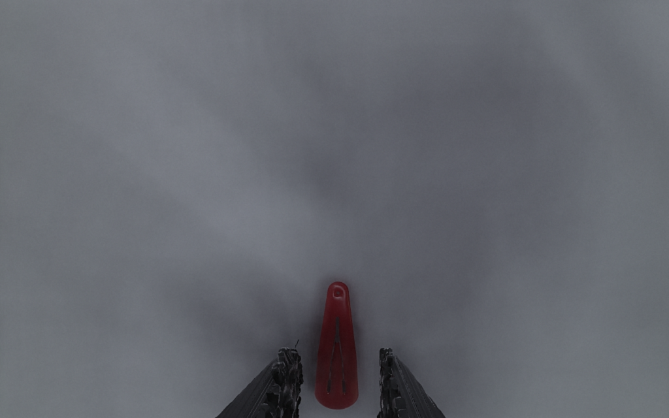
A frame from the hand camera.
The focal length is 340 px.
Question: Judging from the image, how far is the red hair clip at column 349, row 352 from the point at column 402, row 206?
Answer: 43mm

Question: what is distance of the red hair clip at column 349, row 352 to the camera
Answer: 92mm

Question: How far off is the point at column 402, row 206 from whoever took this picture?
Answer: 83mm

